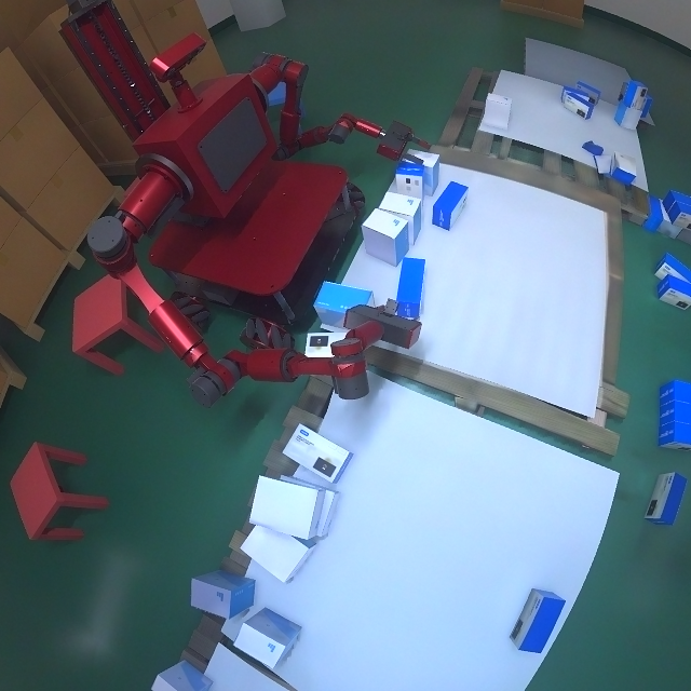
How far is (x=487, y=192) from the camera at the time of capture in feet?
4.108

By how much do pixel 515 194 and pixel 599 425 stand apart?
0.937 metres

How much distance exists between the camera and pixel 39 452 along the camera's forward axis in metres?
0.918

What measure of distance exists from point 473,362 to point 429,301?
0.243 m

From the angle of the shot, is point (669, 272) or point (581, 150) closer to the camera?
point (669, 272)

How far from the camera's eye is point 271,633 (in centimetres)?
67.6

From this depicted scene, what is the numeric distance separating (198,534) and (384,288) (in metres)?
1.057

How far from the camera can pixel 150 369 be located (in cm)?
130.0

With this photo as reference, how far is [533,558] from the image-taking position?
0.750m

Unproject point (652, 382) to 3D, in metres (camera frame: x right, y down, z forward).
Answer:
(1.124, 0.136, 0.940)

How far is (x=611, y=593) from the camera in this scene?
70.3 cm

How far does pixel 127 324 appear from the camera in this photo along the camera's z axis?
1101 millimetres

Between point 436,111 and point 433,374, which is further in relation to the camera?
point 436,111

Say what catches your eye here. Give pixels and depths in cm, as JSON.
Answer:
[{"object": "product box", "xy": [680, 297], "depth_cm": 96.5}]

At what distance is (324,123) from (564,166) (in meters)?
1.345

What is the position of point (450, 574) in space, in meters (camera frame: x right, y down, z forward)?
(0.283, 0.617, 0.779)

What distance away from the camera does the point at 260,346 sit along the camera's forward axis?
107.2 cm

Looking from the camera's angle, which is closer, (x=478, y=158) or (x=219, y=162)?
(x=219, y=162)
